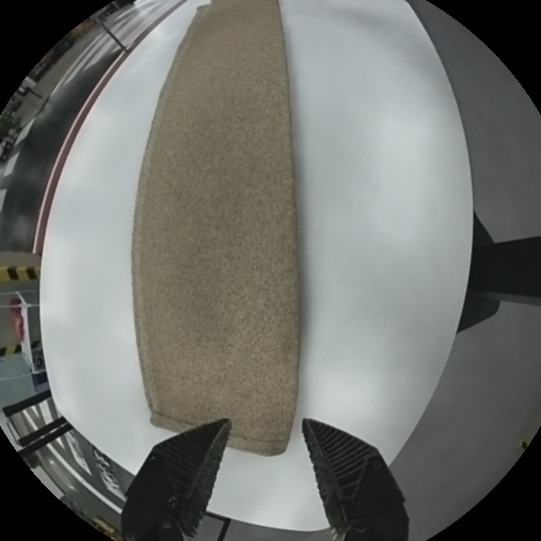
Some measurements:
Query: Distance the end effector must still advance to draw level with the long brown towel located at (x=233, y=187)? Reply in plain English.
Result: Around 60 millimeters forward.
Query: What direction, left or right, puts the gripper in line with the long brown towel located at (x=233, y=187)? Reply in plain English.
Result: Hmm, left.
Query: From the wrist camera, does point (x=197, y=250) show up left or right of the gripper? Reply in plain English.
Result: For point (x=197, y=250), it's left.
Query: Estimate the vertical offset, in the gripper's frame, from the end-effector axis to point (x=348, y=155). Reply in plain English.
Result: The up/down move of the end effector in its own frame that lines it up with point (x=348, y=155) is 198 millimeters up.
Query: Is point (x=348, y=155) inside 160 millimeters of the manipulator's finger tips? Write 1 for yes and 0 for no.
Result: 0
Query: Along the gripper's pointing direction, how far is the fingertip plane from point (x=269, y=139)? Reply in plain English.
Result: 54 millimeters from the fingertips.
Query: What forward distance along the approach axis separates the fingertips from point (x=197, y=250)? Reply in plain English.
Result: It's 63 millimeters.
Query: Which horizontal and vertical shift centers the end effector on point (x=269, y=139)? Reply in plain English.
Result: About 1 millimeter to the right and 208 millimeters up.
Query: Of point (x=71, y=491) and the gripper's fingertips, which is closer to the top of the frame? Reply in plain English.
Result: The gripper's fingertips are closer to the top edge than point (x=71, y=491).
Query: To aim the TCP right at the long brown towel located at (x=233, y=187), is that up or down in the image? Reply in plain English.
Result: Up, toward the long brown towel located at (x=233, y=187).
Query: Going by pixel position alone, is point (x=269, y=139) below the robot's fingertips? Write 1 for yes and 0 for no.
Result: 0.
